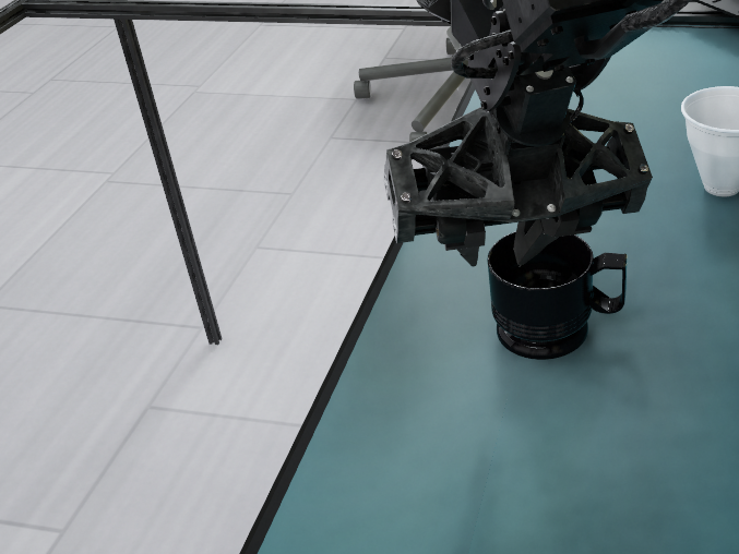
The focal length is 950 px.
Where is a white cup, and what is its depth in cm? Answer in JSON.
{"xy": [711, 115], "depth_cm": 83.6}
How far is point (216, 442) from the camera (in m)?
1.639
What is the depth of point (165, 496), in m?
1.547
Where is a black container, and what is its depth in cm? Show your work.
Pixel: (565, 297)
Edges: (490, 295), (625, 295)
Apparent span = 625 - 490 = 135 px
Real span ≈ 9.7 cm
Distance from the camera = focal length × real span / apparent span = 950 × 9.7 / 135 = 68.3 cm
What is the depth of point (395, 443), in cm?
61.9
